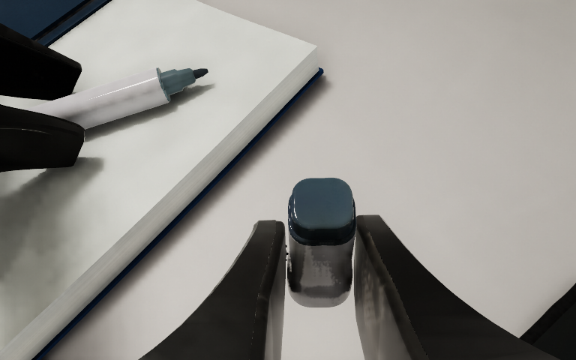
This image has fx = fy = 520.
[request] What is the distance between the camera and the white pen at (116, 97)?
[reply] 238 mm
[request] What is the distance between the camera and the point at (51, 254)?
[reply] 209 mm
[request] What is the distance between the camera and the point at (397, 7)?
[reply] 294 mm
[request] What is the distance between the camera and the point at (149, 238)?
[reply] 223 mm
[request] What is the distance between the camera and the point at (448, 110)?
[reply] 245 mm
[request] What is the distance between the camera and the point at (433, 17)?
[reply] 284 mm
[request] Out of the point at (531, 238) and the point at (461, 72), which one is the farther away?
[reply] The point at (461, 72)
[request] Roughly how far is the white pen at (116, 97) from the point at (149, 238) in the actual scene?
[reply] 67 mm
